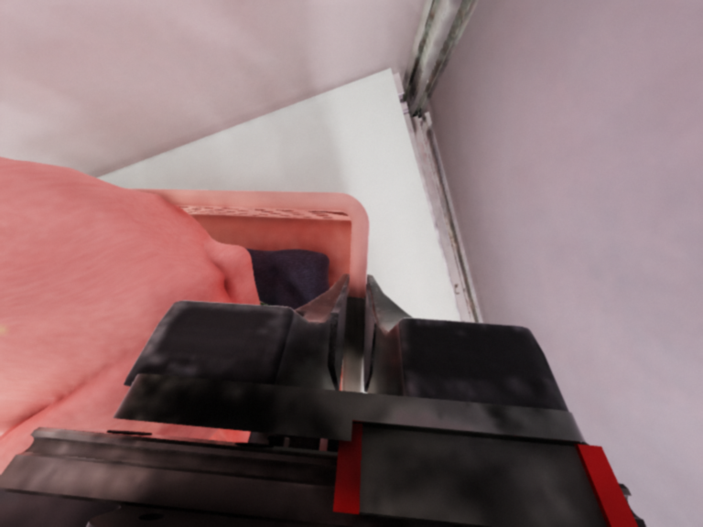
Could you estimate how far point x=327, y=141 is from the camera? 239mm
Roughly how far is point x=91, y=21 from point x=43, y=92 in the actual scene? 75mm
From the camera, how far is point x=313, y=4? 151mm
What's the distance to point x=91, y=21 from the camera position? 125mm
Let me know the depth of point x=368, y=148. 238mm
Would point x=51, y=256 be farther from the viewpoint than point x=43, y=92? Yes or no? No
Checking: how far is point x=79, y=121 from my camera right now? 185mm
